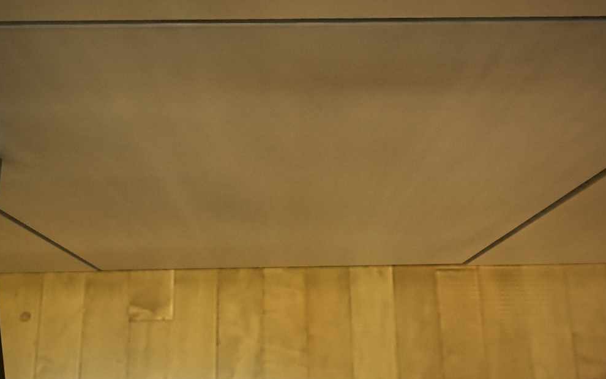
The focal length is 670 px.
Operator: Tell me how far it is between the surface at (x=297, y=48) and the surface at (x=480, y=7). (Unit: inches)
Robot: 2.9
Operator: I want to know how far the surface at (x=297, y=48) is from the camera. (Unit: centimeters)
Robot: 27.4
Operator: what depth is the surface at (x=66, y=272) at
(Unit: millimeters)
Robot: 879
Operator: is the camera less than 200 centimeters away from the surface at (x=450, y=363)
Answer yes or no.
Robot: yes
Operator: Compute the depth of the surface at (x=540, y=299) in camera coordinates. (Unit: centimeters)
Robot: 88.5
